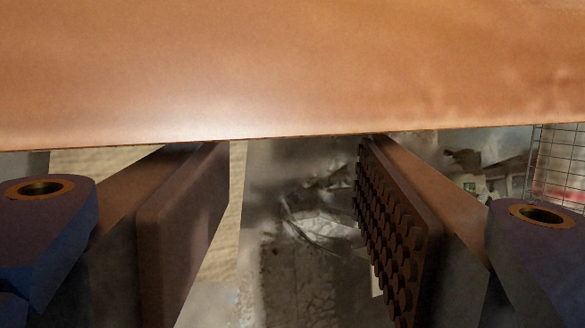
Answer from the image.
<question>Estimate how far from the lens the point at (558, 172) is. Round it. Answer in a sentence.</question>
<answer>The point at (558, 172) lies at roughly 16 inches from the camera.</answer>
<question>Tell me which of the point at (165, 153) and the point at (457, 47) is more distant from the lens. Answer in a sentence.</question>
<answer>Between the point at (457, 47) and the point at (165, 153), the one that lies farther from the camera is the point at (457, 47).</answer>
<question>Length of the straight line joining the point at (558, 172) and the point at (165, 153)? Round it. Answer in a sentence.</question>
<answer>The distance from the point at (558, 172) to the point at (165, 153) is 17 inches.</answer>
